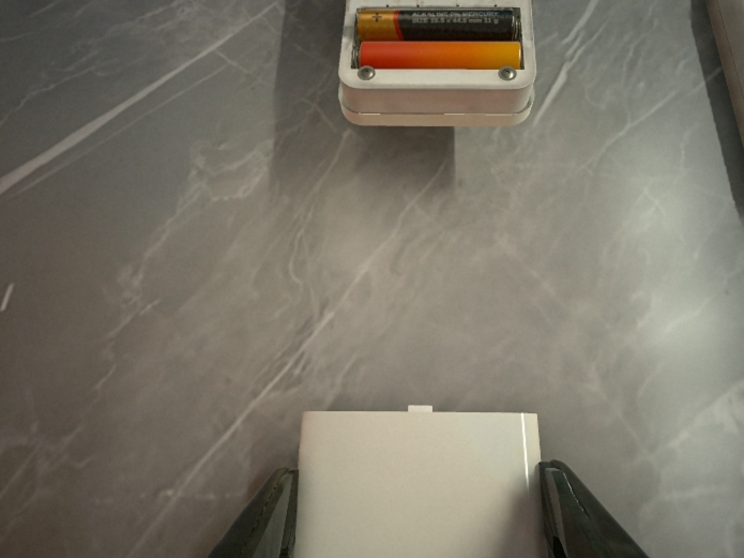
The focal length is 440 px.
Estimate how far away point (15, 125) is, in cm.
15.9
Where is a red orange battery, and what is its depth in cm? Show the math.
Pixel: (418, 53)
Endpoints: (358, 55), (521, 55)
Size in the image = 521 − 358 = 163 px
True size ≈ 4.2 cm
Depth = focal length × true size / size in the image = 440 × 4.2 / 163 = 11.3 cm
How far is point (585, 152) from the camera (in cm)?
15.4
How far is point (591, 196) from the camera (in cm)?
14.8
